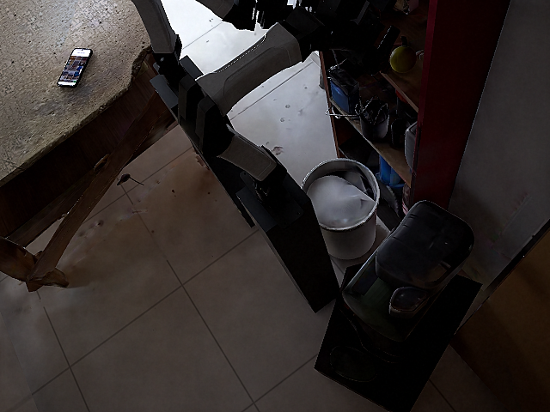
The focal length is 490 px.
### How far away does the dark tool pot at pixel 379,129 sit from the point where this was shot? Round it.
Around 154 cm.

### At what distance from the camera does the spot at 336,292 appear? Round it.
200 cm from the camera.

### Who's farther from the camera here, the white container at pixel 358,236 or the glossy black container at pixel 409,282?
The white container is further away.

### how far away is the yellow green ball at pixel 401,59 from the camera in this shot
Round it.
Its depth is about 114 cm.

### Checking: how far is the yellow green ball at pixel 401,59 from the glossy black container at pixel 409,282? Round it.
It's about 66 cm.

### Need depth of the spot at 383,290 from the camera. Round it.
That's 157 cm.

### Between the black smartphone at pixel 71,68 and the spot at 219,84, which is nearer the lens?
The spot at 219,84 sits closer.

